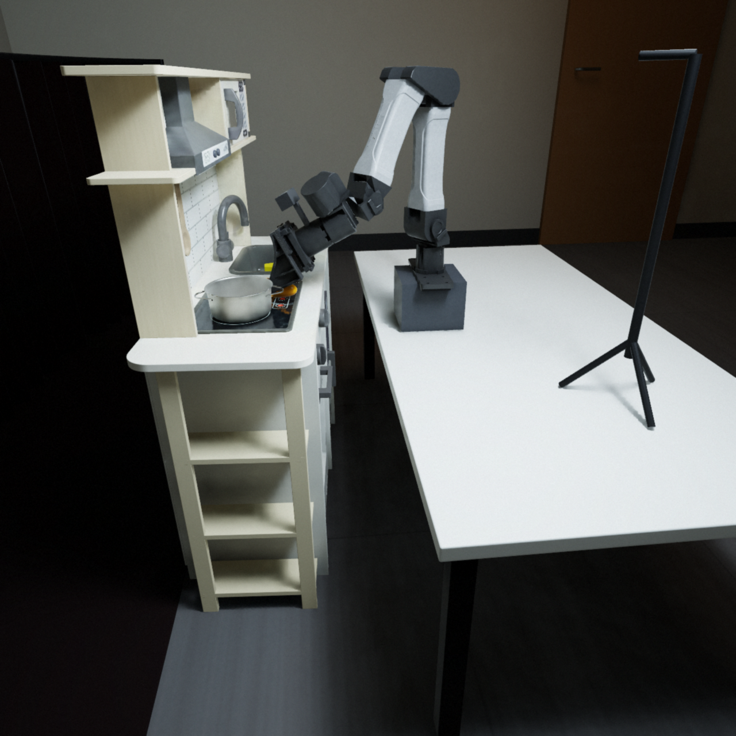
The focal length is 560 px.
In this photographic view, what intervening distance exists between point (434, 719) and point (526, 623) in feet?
0.910

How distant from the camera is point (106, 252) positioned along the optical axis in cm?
242.3

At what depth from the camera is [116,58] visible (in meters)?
2.263

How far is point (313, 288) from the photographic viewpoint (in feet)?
3.846

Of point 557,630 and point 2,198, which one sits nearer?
point 557,630

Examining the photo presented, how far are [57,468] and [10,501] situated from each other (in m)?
0.143

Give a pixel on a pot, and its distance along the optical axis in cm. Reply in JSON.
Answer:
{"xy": [248, 291], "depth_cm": 108.0}

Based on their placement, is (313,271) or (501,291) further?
(501,291)

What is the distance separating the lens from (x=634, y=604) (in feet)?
3.722

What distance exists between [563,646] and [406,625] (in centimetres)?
29.5

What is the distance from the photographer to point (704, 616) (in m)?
1.107

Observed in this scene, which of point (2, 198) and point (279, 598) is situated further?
point (2, 198)

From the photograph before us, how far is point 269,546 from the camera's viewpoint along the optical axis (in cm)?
116.7

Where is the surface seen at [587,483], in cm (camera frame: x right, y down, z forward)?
(30.2, 15.9, 77.5)

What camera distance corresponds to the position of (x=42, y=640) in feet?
3.498

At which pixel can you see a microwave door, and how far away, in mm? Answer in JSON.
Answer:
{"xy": [234, 94], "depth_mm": 1101}

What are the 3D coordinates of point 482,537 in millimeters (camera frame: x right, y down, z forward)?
(140, 206, 686)

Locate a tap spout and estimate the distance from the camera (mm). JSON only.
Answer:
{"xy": [239, 202], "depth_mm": 1379}

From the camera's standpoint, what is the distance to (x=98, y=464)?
156.1cm

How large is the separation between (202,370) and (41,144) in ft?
5.535
